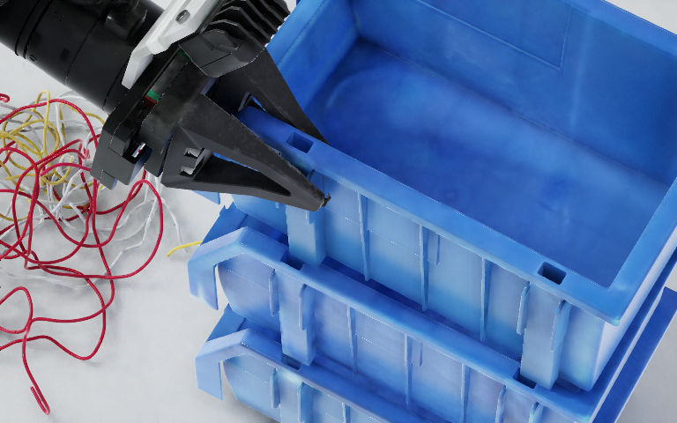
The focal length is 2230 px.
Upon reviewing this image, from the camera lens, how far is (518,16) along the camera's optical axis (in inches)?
43.76

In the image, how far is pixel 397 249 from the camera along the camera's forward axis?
3.571 ft

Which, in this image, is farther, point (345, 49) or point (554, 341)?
point (345, 49)

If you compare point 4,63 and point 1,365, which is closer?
point 1,365

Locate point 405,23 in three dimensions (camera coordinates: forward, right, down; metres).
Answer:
(1.170, 0.035, -0.099)

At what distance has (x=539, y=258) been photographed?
101.0 cm

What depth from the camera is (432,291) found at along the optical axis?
1104 mm

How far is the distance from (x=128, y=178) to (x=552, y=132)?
0.25 metres

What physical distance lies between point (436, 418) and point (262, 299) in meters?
0.18

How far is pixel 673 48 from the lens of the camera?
1066 millimetres

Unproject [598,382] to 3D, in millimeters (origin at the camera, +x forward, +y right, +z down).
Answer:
(1104, 129, 85)

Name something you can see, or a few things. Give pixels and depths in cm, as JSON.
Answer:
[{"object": "white cable", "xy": [141, 243], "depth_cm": 139.4}, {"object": "yellow cable", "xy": [57, 147], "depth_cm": 140.4}]

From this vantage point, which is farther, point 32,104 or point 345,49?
point 32,104

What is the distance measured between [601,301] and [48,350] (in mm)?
473

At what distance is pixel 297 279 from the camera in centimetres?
114.1

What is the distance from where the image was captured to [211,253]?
1.17 m

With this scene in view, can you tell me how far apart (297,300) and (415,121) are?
114 millimetres

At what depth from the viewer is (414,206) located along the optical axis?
3.359 feet
